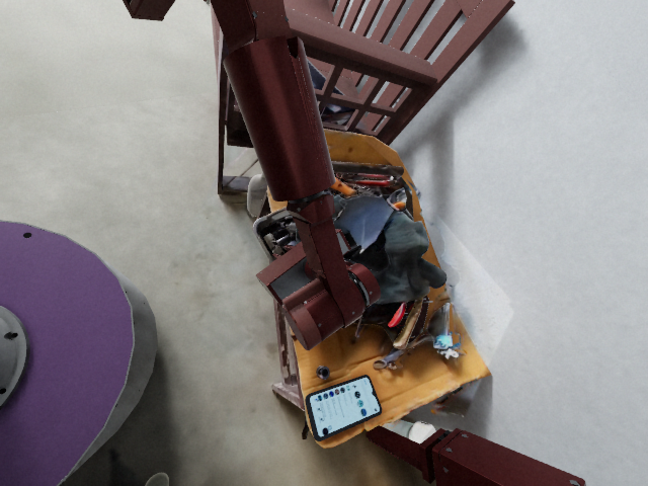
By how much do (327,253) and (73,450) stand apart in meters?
0.585

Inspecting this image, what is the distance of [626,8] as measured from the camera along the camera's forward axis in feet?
1.429

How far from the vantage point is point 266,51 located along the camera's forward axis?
15.4 centimetres

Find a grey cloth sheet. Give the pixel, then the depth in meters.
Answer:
(368,223), 0.607 meters

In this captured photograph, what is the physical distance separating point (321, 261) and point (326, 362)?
40.5cm

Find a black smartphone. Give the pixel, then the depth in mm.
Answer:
(353,403), 508 mm

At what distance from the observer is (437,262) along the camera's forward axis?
0.802 metres

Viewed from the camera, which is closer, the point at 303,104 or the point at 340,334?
the point at 303,104

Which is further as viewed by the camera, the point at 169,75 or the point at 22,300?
the point at 169,75

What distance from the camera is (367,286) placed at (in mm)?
267

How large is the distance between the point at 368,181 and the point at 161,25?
139.3 centimetres

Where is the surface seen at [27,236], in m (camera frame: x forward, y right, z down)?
(0.494, -0.601, -0.013)

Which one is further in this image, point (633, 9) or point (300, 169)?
point (633, 9)

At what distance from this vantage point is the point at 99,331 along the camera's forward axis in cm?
48.5

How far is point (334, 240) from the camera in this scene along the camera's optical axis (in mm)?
235

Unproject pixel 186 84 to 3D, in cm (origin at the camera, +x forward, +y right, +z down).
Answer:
(115.0, -64.9, -74.9)

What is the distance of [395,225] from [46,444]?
0.800 m

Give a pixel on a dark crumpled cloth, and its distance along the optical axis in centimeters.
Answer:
[414, 241], 63.3 centimeters

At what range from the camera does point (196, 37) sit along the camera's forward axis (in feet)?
4.196

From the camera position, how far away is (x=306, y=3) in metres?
1.183
